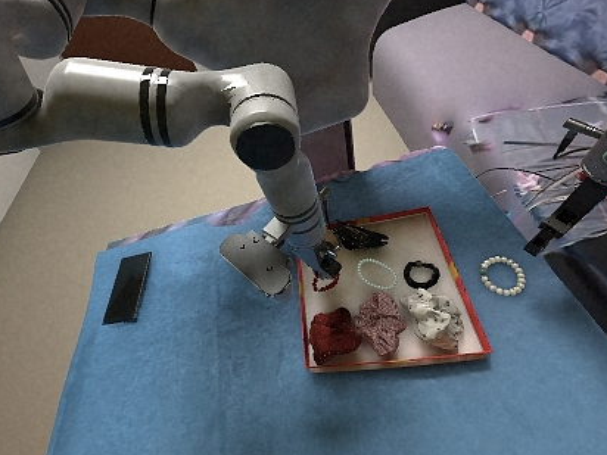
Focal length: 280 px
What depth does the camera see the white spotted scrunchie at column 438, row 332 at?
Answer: Its depth is about 40.4 cm.
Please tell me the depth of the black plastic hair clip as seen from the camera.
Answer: Roughly 53.9 cm.
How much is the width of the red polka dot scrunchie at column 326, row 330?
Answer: It's about 7.0 cm across.
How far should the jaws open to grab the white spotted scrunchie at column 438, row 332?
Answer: Best guess: 7.7 cm.
